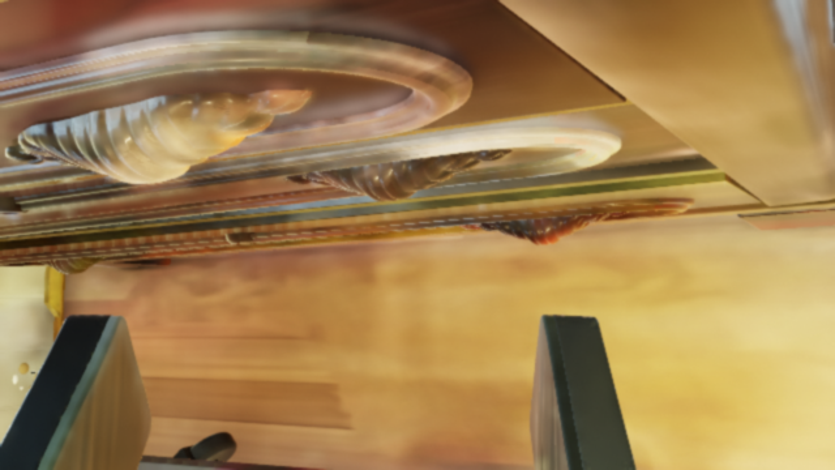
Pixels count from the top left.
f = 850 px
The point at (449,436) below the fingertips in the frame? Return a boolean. True.
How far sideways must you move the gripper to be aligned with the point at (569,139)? With respect to the gripper tips, the lateral displacement of the point at (569,139) is 8.4 cm to the right.
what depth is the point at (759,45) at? The distance between the camera and the point at (759,45) comes out to 23.5 cm.
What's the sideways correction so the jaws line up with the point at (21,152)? Relative to the jaws, the side-to-side position of the point at (21,152) is 14.7 cm to the left.
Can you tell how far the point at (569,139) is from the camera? The picture puts the point at (569,139) at a depth of 41.0 cm.
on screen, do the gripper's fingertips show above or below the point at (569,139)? In the picture, the gripper's fingertips are below the point at (569,139).
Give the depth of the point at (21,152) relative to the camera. The distance between the lens and the point at (21,152) is 33.8 cm.
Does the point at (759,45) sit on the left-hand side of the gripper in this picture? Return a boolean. false
